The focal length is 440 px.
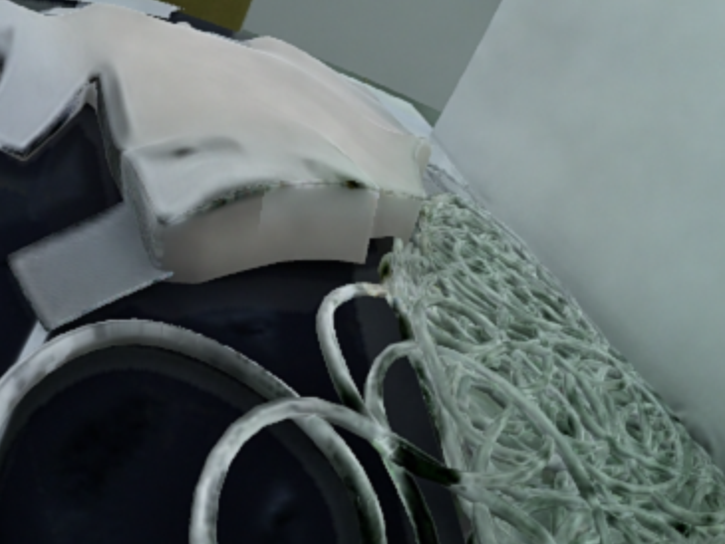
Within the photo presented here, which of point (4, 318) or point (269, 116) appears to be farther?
point (269, 116)

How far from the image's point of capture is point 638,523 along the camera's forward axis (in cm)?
6.2

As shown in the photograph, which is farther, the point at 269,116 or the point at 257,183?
the point at 269,116

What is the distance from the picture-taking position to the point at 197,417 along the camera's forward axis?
0.183 ft

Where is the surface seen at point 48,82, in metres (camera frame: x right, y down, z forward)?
(-0.081, -0.047, 0.085)

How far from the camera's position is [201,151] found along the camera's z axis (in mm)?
76

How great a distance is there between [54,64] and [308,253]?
0.288 ft

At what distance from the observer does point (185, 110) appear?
0.310 ft

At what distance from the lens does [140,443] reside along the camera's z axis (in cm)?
4.8

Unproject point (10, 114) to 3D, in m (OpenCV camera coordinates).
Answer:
(-0.083, -0.034, 0.075)

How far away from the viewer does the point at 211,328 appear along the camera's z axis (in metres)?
0.069

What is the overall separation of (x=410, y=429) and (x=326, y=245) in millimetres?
42

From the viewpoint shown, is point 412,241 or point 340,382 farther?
point 412,241

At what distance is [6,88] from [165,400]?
0.291 feet

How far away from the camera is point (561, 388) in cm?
9.9

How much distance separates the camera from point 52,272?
56 millimetres
